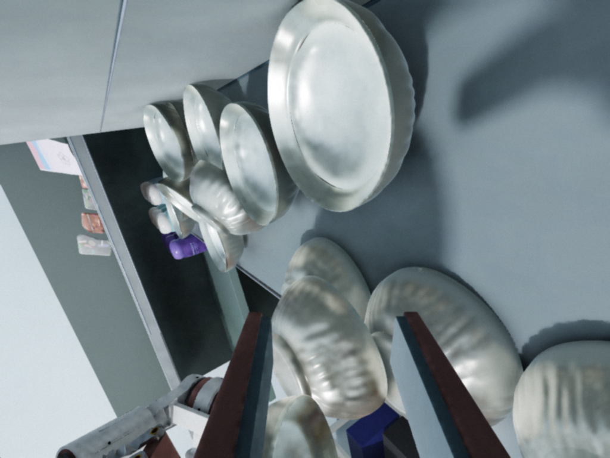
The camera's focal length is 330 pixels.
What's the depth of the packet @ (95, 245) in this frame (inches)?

40.5 in.

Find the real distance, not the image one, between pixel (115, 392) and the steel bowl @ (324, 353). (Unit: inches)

61.9 in.

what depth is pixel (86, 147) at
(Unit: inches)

34.0 in.

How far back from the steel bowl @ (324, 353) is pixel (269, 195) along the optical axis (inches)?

4.9 in.

